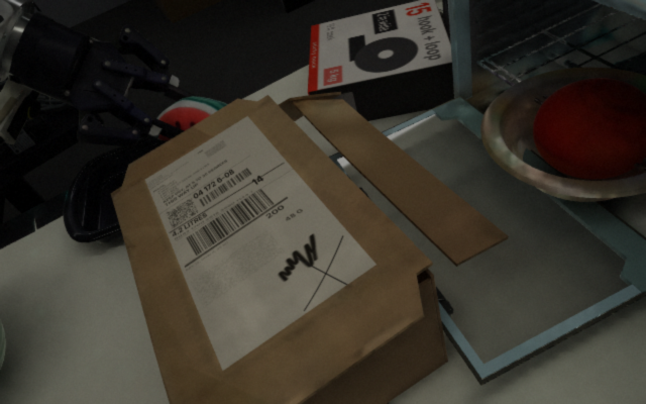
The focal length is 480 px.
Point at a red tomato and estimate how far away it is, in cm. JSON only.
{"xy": [598, 122], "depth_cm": 32.5}
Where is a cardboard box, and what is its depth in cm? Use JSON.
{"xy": [331, 277], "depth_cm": 27.8}
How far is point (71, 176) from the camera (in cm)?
207.6
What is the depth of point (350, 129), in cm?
41.0
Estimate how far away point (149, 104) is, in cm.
234.3
